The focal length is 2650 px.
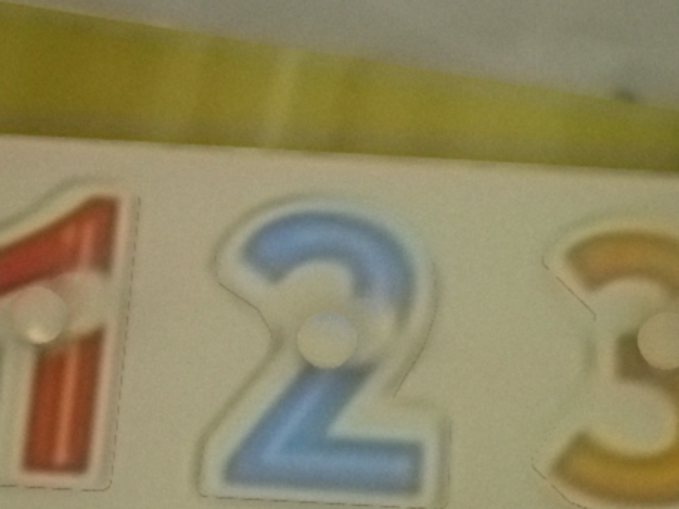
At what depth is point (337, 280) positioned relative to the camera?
0.494m

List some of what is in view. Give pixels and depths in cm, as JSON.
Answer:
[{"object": "red number", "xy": [61, 362], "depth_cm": 48.6}]

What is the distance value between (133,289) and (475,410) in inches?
2.67

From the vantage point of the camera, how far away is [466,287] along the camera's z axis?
1.620 feet

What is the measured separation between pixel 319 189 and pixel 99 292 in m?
0.047

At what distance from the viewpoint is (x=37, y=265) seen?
49.5 centimetres

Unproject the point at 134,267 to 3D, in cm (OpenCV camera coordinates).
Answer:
(-3.8, 0.2, 49.5)

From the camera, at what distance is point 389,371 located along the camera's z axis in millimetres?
485

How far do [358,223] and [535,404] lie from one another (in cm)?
4.9

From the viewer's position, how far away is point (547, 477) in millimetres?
475

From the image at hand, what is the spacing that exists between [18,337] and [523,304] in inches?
3.69

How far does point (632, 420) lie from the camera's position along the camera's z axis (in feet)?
1.578

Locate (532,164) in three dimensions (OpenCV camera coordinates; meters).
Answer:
(0.037, -0.017, 0.506)

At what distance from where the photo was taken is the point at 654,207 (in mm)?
502

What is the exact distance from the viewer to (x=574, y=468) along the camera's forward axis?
18.75 inches
